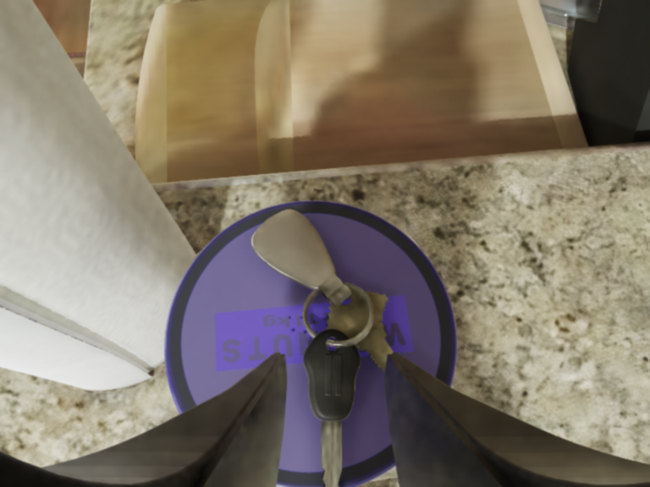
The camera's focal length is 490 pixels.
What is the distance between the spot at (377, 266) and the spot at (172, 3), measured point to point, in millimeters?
547 mm
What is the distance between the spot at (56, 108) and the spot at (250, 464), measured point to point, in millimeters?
143 mm
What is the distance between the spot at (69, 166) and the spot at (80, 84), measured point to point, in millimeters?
35 mm
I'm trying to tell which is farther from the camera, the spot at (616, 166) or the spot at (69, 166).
The spot at (616, 166) lies farther out.
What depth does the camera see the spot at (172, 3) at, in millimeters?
Approximately 604 mm.
